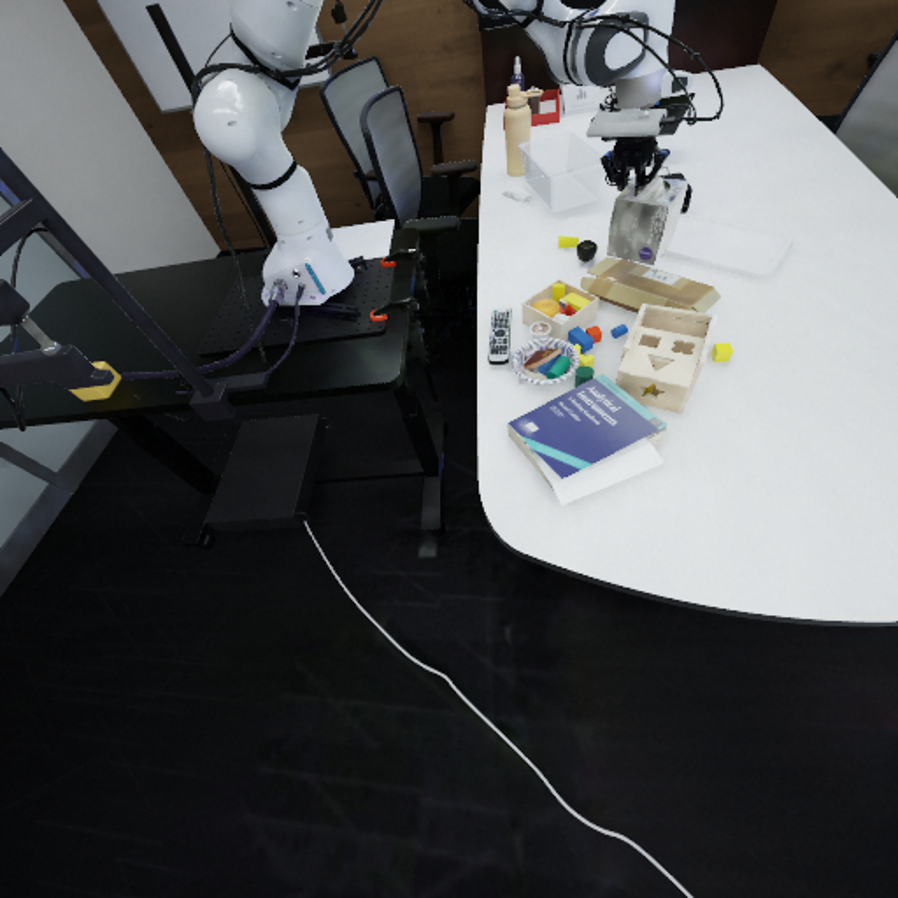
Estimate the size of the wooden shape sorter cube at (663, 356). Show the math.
True size ~ 19.7 cm
Edge pixels: (650, 406), (677, 309)
Size in the image = sqrt((677 - 650)**2 + (406 - 309)**2) = 101 px
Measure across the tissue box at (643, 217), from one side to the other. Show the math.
True size ~ 14.7 cm
Edge pixels: (612, 210), (676, 225)
Size in the image = sqrt((676 - 612)**2 + (225 - 210)**2) = 66 px
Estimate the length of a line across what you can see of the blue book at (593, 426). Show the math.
True size ~ 24.2 cm
Edge pixels: (529, 459), (639, 404)
Size in the image = sqrt((639 - 529)**2 + (459 - 404)**2) = 123 px
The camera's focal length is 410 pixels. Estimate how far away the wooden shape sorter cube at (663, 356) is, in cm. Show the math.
Distance from the camera = focal length * true size / size in the image = 410 * 19.7 / 101 = 80.0 cm
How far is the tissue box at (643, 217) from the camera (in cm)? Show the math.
Distance from the camera = focal length * true size / size in the image = 410 * 14.7 / 66 = 91.3 cm
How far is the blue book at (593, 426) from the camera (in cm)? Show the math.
Distance from the camera = focal length * true size / size in the image = 410 * 24.2 / 123 = 80.7 cm
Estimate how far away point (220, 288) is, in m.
1.154
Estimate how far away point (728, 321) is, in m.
0.975
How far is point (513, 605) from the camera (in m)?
1.396
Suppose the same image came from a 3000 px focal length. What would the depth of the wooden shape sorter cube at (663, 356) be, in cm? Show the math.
Distance from the camera = focal length * true size / size in the image = 3000 * 19.7 / 101 = 585.1 cm
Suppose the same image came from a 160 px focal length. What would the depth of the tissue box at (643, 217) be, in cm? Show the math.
Distance from the camera = focal length * true size / size in the image = 160 * 14.7 / 66 = 35.6 cm
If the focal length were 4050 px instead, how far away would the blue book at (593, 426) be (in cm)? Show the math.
Distance from the camera = focal length * true size / size in the image = 4050 * 24.2 / 123 = 796.8 cm
